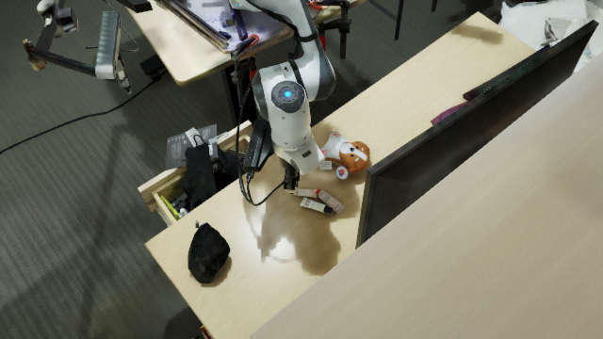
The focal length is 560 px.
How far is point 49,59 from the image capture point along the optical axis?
4.118 feet

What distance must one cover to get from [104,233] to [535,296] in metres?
2.013

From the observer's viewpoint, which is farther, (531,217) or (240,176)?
(240,176)

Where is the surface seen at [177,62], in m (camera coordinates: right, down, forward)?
(-0.357, -0.309, 1.604)

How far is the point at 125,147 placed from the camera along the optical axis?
8.041ft

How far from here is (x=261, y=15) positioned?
1.677 m

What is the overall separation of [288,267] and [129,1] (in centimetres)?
97.2

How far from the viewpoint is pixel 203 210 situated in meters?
1.408

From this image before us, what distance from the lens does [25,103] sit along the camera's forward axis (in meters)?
2.604

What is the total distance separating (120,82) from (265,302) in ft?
1.933

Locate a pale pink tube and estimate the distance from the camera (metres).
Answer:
(331, 201), 1.397 metres

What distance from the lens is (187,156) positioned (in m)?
1.575

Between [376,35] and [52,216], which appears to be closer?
[52,216]

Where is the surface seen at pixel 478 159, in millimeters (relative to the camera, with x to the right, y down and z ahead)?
(180, -10, 566)

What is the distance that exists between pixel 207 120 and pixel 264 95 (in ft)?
4.610

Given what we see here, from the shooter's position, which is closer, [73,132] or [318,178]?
[318,178]

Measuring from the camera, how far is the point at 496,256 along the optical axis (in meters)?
0.512

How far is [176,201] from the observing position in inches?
64.48
